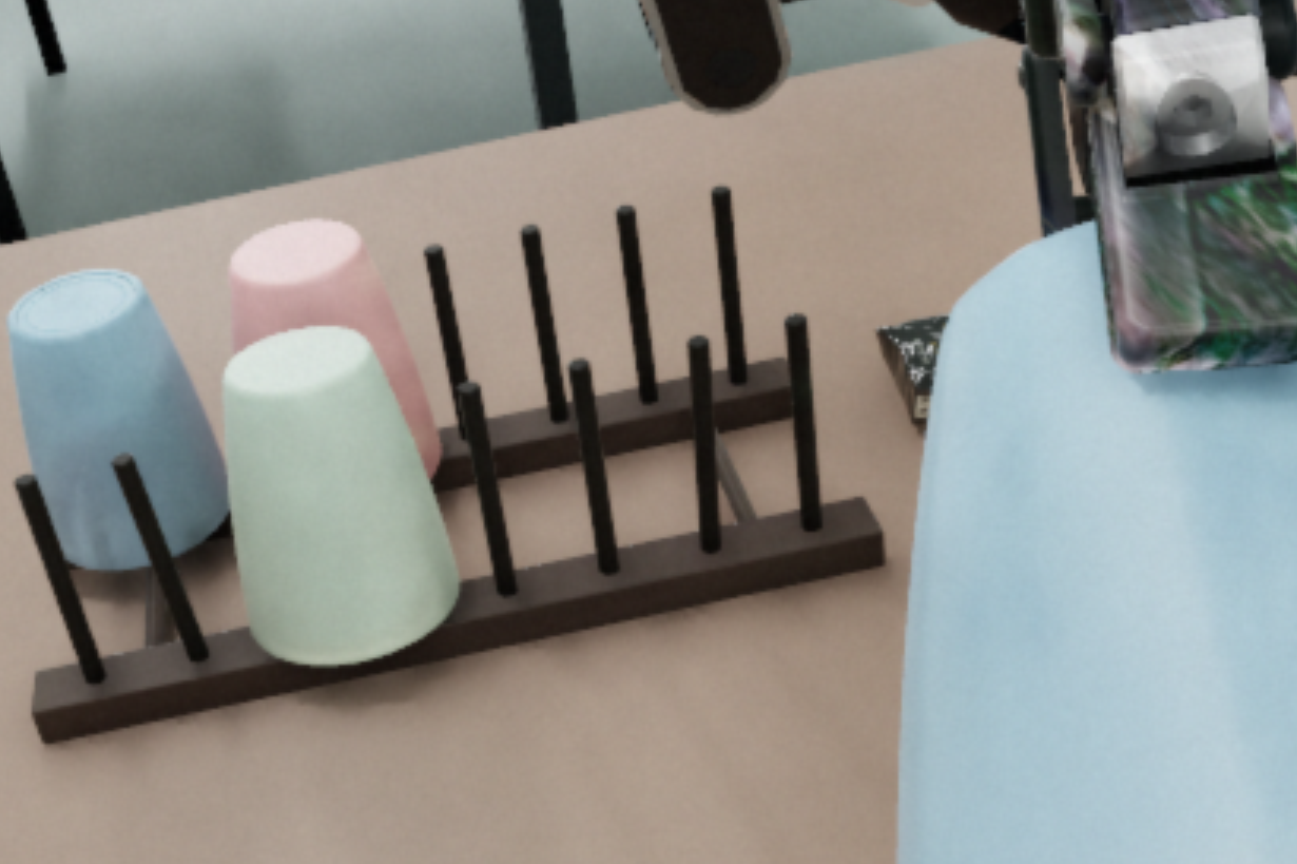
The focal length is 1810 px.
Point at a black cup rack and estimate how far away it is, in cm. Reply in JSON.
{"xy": [105, 697], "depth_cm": 66.5}
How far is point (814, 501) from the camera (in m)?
0.673
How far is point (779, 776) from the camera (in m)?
0.602
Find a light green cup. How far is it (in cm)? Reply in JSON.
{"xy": [346, 482], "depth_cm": 62.9}
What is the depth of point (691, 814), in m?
0.595
